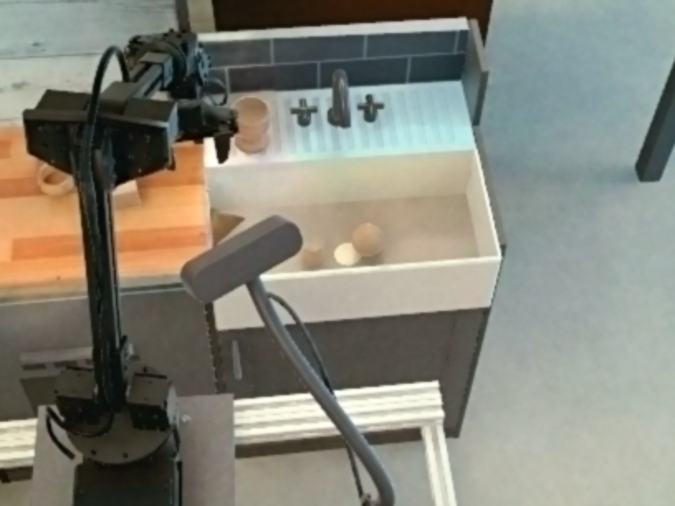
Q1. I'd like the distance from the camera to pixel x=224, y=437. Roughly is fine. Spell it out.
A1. One hundred eleven centimetres

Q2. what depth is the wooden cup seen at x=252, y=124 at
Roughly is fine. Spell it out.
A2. One hundred thirty-five centimetres

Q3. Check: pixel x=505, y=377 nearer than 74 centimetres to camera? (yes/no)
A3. No

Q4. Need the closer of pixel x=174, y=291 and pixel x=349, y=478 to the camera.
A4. Pixel x=174, y=291

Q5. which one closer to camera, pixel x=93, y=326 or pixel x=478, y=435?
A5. Pixel x=93, y=326

